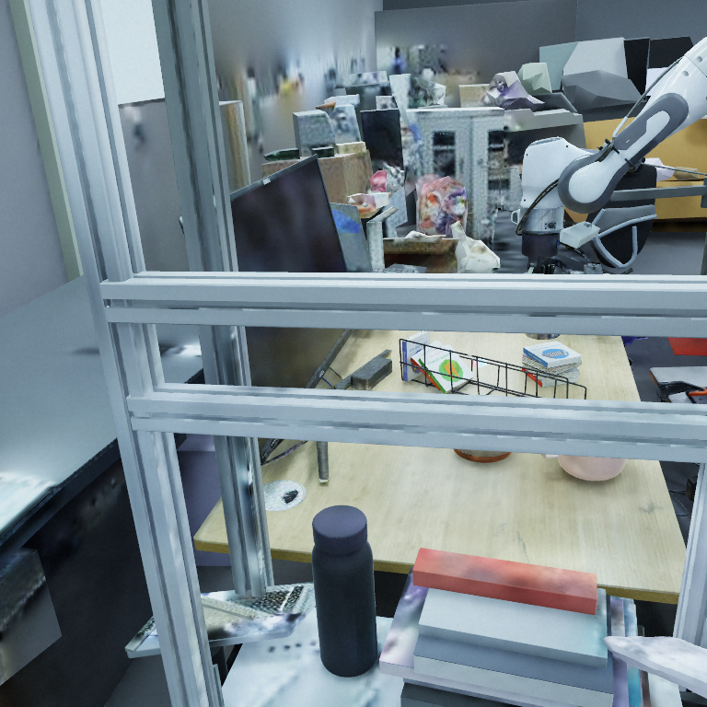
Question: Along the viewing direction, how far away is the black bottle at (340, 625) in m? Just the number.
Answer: 0.91

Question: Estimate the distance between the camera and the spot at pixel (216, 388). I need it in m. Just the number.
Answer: 0.68

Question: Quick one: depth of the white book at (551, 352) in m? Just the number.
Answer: 1.62

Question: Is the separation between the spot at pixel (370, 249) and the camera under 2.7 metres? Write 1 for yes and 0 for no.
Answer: 0

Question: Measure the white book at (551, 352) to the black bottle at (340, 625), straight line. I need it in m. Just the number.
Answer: 0.92

